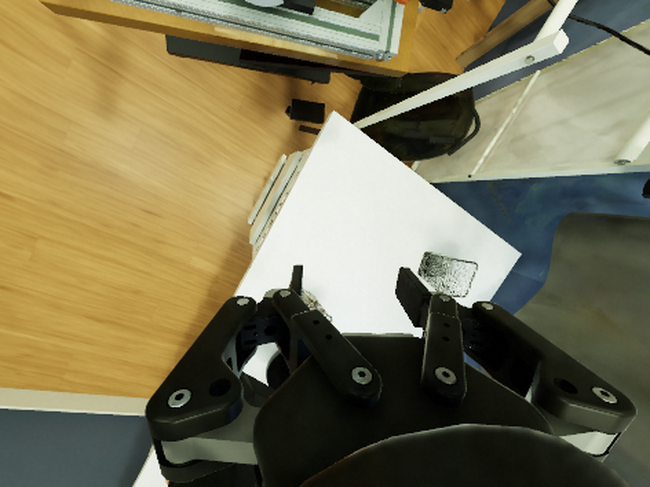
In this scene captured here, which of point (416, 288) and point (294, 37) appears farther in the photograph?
point (294, 37)

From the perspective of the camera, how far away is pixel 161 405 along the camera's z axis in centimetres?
6.4

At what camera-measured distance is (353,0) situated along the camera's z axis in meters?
0.44

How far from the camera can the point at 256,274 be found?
1.936 feet

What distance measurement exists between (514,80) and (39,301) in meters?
2.20

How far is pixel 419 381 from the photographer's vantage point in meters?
0.08

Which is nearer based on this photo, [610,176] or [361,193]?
[361,193]

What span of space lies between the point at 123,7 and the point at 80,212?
1.03m

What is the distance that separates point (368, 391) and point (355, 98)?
138.4 cm

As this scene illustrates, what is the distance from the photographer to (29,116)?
0.95m

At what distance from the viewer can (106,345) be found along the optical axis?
48.71 inches

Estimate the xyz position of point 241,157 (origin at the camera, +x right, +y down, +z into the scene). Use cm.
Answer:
(-38.3, -39.4, 116.8)

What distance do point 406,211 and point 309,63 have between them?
0.41 meters

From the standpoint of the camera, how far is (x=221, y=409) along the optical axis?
0.214ft

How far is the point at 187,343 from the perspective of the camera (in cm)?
134.2

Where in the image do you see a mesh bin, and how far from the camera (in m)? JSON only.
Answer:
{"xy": [430, 260], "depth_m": 0.665}

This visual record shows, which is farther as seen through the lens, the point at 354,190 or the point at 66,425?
the point at 66,425

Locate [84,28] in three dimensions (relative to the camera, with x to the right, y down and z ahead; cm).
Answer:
(-86.2, -77.1, 92.6)
